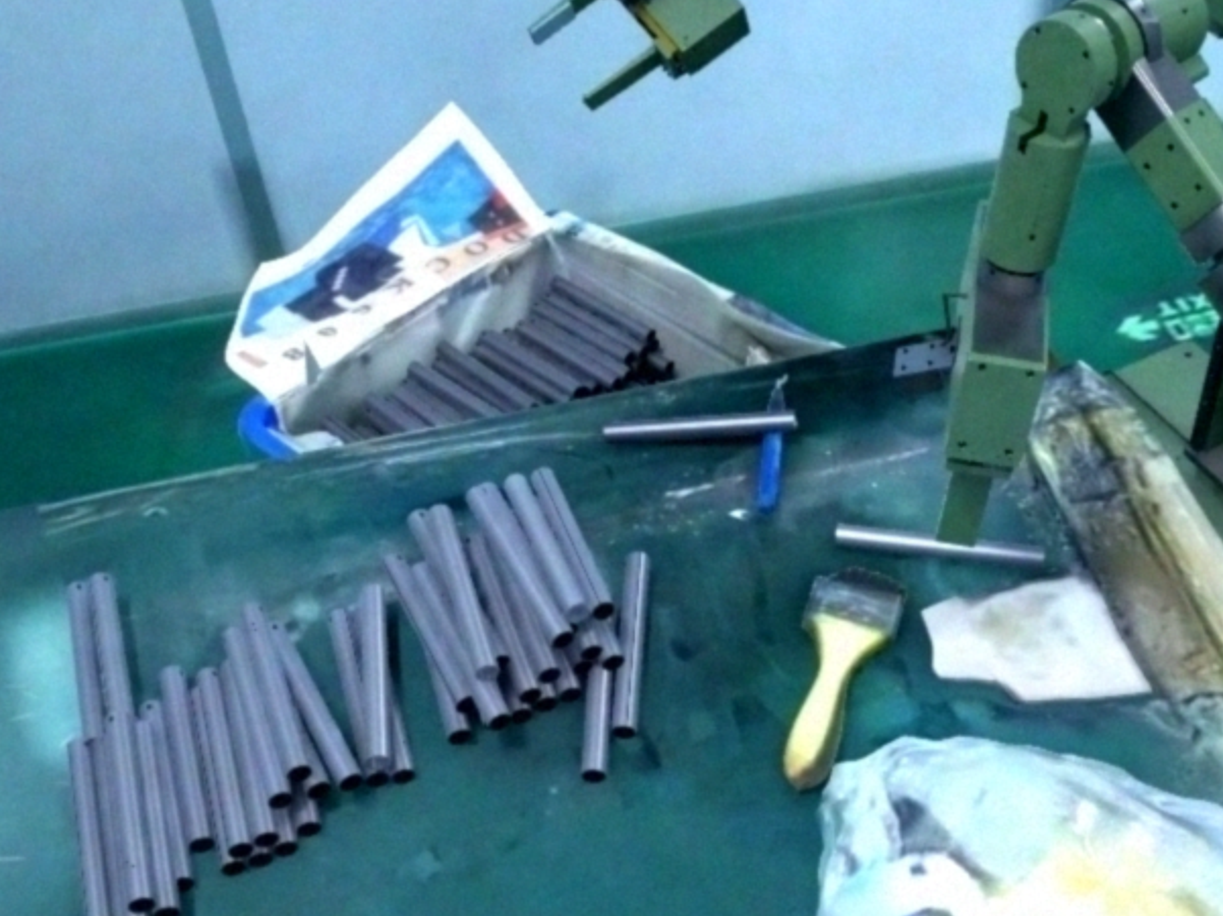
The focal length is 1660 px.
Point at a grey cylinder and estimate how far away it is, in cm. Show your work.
Pixel: (1020, 552)
Opposite edges: (836, 535), (1043, 558)
Size in pixels = sqrt((1043 - 836)**2 + (558 - 535)**2) = 208 px
Real size ~ 13.9 cm
Distance from the camera = focal length * real size / size in pixels = 1660 * 13.9 / 208 = 110.9 cm
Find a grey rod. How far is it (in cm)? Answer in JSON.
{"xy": [560, 573], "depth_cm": 105.5}
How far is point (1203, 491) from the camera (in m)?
1.89
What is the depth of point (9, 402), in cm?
250.5
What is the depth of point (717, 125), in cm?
256.1
